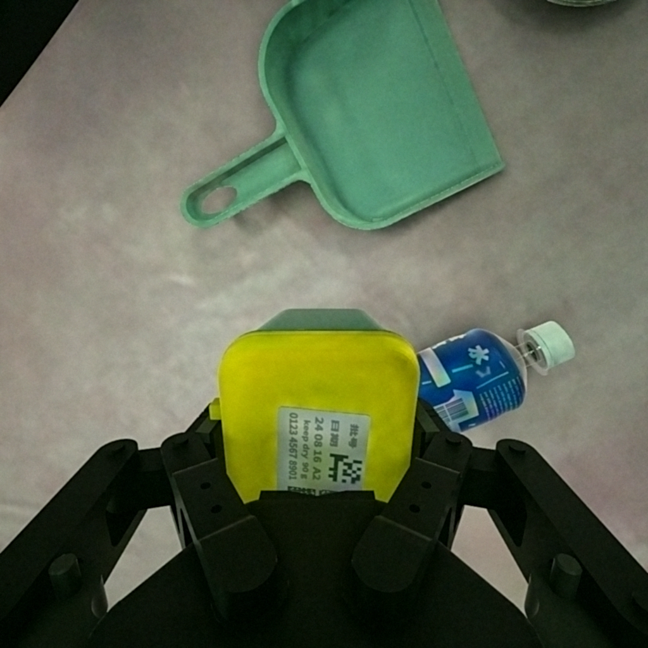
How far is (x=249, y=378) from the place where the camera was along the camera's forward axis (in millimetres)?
115

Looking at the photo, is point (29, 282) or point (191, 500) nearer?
point (191, 500)

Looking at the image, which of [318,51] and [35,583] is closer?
[35,583]

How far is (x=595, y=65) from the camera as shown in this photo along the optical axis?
237mm

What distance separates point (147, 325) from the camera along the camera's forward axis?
0.292 m

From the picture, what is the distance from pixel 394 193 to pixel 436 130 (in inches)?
1.91

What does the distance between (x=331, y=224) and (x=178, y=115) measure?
0.128 meters

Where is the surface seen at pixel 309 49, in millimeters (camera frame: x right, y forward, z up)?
(-10, 237, 179)

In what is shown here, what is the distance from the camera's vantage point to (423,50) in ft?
0.774

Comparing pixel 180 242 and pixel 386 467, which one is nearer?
pixel 386 467

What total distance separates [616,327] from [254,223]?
290 mm

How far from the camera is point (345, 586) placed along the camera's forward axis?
0.072 m

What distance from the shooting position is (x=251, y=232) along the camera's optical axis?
27.1cm

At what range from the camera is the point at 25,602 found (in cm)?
7.1

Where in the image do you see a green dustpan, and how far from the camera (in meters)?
(373, 93), 0.243 meters

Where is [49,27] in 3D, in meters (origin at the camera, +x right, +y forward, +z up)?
(-0.202, 0.267, 0.218)

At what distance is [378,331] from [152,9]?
26.7cm

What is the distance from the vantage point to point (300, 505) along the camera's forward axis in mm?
93
